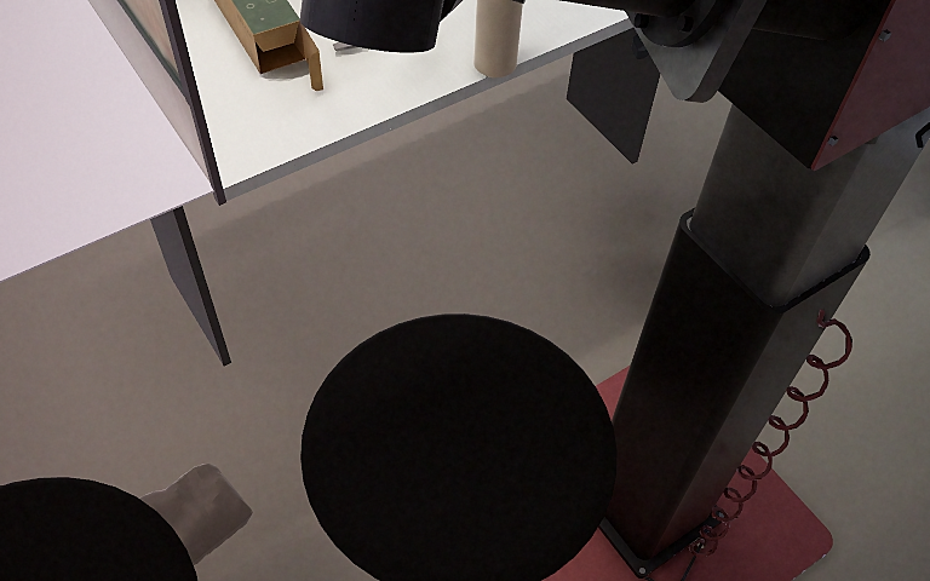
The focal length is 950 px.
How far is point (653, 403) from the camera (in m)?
1.29
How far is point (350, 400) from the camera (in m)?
1.30
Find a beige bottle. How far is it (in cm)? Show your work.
Position in the image: (505, 27)
Edges: (474, 37), (519, 39)
Size in the image = sqrt((519 - 474)^2 + (39 - 37)^2) = 45 px
Physical size: about 5.6 cm
Depth = focal length * physical size / size in the image = 950 * 5.6 / 45 = 118.2 cm
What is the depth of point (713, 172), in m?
0.98
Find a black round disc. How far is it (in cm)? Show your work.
Position in the image: (523, 449)
Edges: (301, 447), (616, 447)
Size in the image = 616 - 301 = 315 px
Physical size: about 42.2 cm
Depth = focal length * physical size / size in the image = 950 * 42.2 / 315 = 127.3 cm
